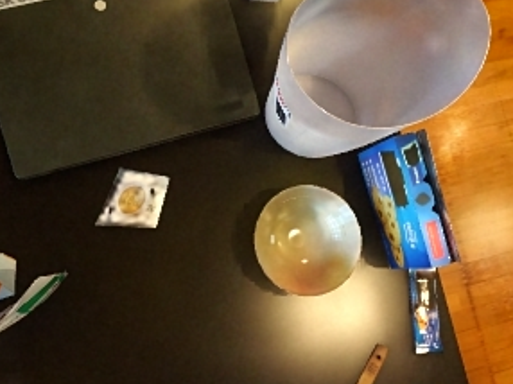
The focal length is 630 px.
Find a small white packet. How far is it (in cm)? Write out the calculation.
Location: (140, 207)
Edges: (125, 225), (140, 172)
Size in pixels = √((140 − 125)² + (225 − 172)²) = 55 px
Actual size ≈ 8.4 cm
Depth = focal length × actual size ÷ size in pixels = 630 × 8.4 ÷ 55 = 96.2 cm
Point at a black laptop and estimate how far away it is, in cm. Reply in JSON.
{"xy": [176, 17], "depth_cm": 98.4}
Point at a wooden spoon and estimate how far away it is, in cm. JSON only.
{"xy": [373, 361], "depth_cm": 97.7}
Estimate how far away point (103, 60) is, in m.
0.952
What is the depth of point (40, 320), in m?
0.902
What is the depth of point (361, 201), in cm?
102.1
